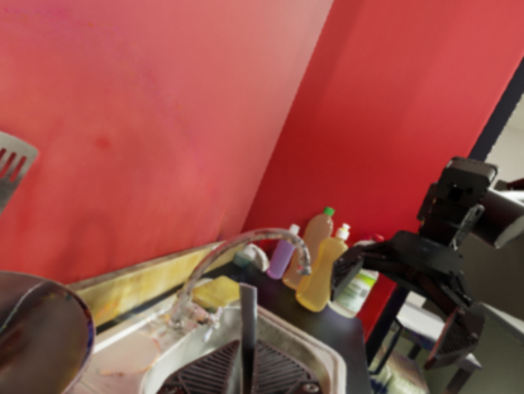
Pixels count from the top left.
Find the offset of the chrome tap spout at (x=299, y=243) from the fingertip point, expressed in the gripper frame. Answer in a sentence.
The fingertips will meet the chrome tap spout after a gripper-frame move of 6.4 centimeters to the right, 6.7 centimeters up and 23.7 centimeters forward.

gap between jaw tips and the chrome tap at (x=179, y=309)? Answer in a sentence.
The chrome tap at (x=179, y=309) sits 33.7 centimeters from the gripper's fingertips.

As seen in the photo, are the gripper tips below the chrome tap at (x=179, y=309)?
Yes.

